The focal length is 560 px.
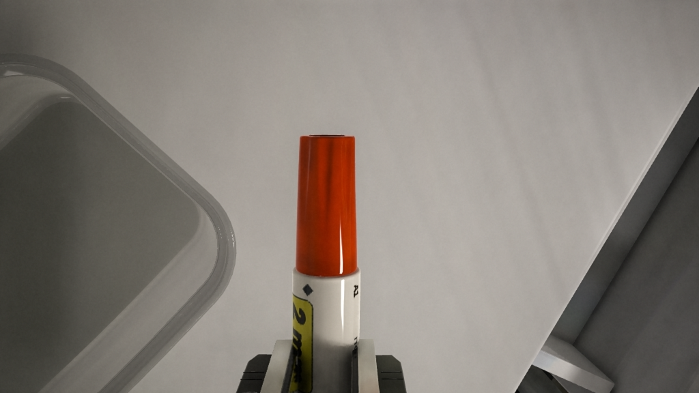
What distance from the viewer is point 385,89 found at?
0.247 metres

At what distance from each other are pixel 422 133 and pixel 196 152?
10.1 cm

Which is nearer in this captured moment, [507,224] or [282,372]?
[282,372]

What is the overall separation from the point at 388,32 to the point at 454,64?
3.3 centimetres

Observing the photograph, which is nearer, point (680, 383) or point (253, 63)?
point (253, 63)

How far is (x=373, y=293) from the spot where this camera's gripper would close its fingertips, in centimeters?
10.8

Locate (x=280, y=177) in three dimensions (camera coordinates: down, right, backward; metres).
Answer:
(-0.008, -0.031, -0.249)

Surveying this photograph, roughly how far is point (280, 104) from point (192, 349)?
121 millimetres

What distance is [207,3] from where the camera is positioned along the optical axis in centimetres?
22.8

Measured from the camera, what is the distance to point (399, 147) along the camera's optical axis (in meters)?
0.254

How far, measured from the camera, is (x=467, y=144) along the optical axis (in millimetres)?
259

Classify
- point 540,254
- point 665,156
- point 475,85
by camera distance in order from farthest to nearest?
point 665,156 → point 540,254 → point 475,85

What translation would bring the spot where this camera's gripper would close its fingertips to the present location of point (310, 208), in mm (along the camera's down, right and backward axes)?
(-47, -3, 19)

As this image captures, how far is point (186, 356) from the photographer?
0.855 ft

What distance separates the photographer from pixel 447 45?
247mm

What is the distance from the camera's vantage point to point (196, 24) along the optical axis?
229 millimetres

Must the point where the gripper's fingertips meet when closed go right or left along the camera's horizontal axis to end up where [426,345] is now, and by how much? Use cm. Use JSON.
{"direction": "right", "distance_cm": 4.5}

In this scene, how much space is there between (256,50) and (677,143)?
416mm

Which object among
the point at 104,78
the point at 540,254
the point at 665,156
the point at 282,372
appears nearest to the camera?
the point at 282,372

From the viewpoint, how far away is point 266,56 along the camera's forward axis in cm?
23.6

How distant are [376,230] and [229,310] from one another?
7.8cm

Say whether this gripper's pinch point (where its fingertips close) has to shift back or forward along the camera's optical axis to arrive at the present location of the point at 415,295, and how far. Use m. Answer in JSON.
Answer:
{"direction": "forward", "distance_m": 0.110}

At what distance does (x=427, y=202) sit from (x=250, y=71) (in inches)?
3.95

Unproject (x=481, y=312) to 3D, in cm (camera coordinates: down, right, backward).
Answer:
(5.9, 6.6, -28.0)

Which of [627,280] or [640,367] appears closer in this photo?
[640,367]

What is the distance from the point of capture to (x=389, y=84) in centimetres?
24.7

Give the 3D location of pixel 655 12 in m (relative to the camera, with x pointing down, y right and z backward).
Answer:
(-0.086, 0.142, -0.259)
